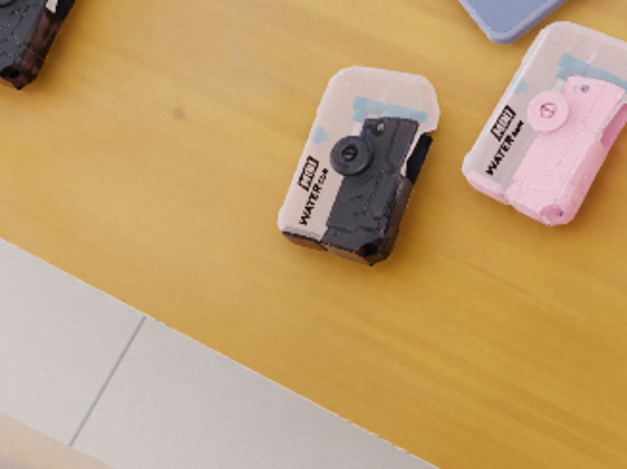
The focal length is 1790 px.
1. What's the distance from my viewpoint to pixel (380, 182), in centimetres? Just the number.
86
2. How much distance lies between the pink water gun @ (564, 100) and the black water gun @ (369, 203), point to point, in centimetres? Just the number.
11
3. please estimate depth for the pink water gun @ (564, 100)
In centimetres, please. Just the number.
83
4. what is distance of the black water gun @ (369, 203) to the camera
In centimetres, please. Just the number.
86
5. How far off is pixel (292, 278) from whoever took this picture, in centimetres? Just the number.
89
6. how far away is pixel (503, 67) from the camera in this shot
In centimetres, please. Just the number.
88
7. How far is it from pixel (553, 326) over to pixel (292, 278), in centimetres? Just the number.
14
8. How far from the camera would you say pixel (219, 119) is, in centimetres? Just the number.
94
